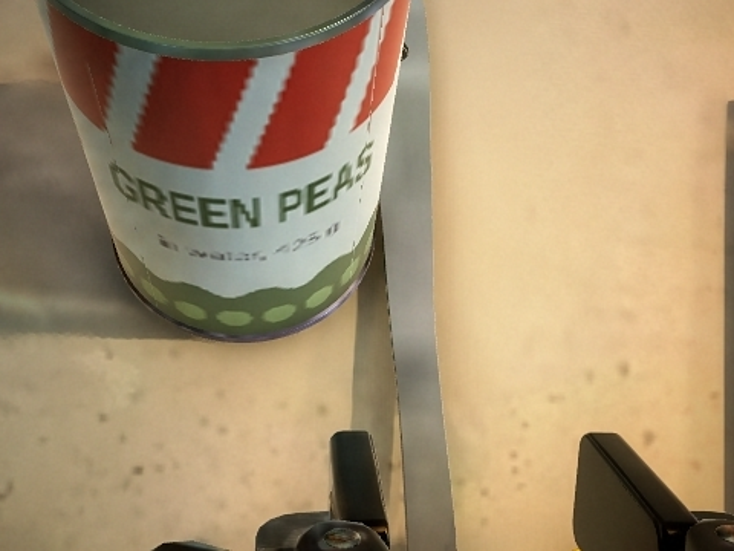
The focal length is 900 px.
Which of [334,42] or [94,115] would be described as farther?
[94,115]

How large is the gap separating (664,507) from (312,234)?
0.326 ft

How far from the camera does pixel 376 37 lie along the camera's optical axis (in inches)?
6.35

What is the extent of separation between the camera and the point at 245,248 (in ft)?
0.65

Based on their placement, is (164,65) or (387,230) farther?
(387,230)

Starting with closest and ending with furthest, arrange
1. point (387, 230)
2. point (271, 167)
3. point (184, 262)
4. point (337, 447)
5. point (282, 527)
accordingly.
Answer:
point (282, 527)
point (337, 447)
point (271, 167)
point (184, 262)
point (387, 230)

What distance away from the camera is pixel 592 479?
159mm

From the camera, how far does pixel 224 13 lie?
151 millimetres

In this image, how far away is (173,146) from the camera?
6.59 inches

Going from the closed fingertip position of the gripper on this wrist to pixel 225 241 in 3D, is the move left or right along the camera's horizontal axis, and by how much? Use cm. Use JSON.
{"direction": "left", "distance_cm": 5.0}

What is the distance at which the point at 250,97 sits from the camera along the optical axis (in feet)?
0.51

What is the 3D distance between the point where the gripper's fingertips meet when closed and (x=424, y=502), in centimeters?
3.0

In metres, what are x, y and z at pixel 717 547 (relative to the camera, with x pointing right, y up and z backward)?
(0.046, -0.036, -0.119)

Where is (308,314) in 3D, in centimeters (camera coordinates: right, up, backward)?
(-1.6, -1.0, -23.9)

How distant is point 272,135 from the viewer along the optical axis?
16.6 centimetres

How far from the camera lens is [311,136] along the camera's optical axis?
0.17 m

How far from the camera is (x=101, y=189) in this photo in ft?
0.67

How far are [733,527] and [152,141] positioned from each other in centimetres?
11.7

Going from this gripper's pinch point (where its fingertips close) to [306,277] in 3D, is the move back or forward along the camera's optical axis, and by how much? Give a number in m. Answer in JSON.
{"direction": "forward", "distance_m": 0.052}

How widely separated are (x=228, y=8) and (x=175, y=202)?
0.05 m

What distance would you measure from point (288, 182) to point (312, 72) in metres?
0.03

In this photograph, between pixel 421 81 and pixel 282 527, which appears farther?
pixel 421 81

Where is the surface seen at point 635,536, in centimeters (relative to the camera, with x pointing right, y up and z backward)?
(4.2, -4.0, -13.9)

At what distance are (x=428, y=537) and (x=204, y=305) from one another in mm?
80

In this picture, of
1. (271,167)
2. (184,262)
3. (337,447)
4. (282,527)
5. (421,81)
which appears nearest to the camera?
(282,527)

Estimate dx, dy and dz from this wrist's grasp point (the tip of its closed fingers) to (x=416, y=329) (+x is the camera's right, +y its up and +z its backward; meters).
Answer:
(-0.007, 0.025, -0.059)

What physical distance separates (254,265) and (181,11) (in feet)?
0.23
